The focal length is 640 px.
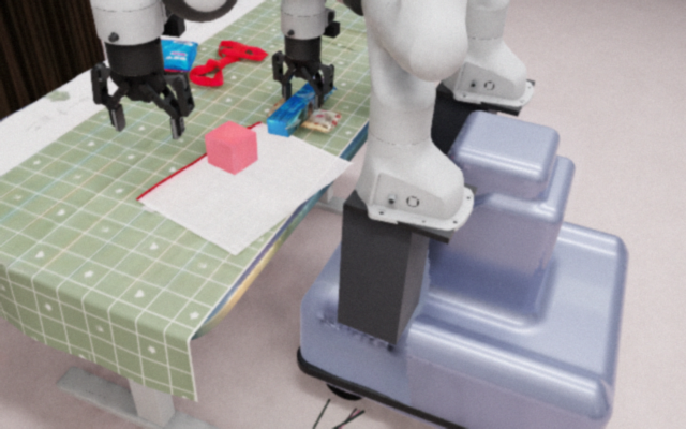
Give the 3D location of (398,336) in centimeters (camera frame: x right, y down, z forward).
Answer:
(11.7, 25.9, 135.8)

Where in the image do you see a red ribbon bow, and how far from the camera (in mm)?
(194, 74), 1535 mm

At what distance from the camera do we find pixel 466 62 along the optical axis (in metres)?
1.471

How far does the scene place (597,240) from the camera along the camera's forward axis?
5.463ft

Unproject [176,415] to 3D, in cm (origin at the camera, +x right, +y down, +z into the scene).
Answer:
(-42.4, 51.1, 162.3)

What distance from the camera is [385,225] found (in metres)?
1.182

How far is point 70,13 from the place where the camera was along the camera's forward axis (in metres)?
1.865

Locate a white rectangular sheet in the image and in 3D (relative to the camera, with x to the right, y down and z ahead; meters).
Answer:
(197, 194), at (-0.270, -0.037, 1.188)

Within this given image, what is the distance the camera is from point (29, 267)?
40.61 inches

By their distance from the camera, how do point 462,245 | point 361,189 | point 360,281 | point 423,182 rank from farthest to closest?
point 462,245 > point 360,281 > point 361,189 > point 423,182

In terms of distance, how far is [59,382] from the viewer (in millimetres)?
1685

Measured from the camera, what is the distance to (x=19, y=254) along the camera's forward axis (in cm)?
105.3

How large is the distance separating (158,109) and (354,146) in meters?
0.453

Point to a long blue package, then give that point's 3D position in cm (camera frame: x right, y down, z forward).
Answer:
[283,121], at (-12.2, -19.0, 130.5)

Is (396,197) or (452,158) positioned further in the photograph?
(452,158)

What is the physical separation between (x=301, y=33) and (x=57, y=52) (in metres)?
0.989

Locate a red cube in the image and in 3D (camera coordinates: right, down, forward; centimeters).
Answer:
(234, 152), at (-20.6, -11.7, 120.7)

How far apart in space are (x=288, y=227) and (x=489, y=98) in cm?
64.2

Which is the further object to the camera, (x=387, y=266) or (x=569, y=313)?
(x=569, y=313)

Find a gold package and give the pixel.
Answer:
(326, 124)

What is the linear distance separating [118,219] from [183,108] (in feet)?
1.031

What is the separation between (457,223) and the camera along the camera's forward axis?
1.141m
